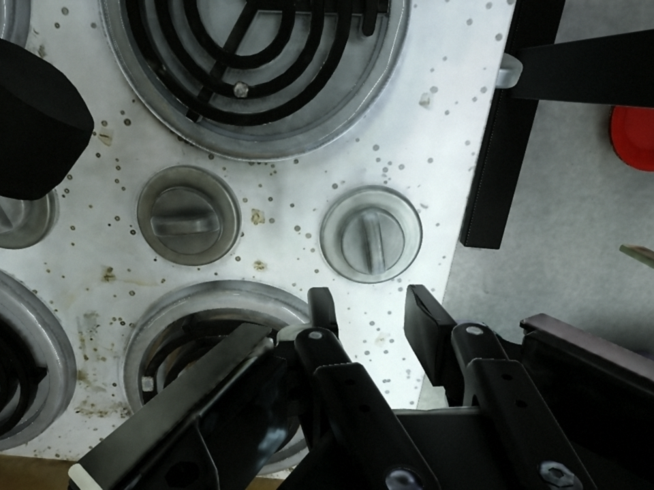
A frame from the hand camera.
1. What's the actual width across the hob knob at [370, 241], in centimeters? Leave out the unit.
3.3
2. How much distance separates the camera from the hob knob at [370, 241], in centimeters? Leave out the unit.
20.8
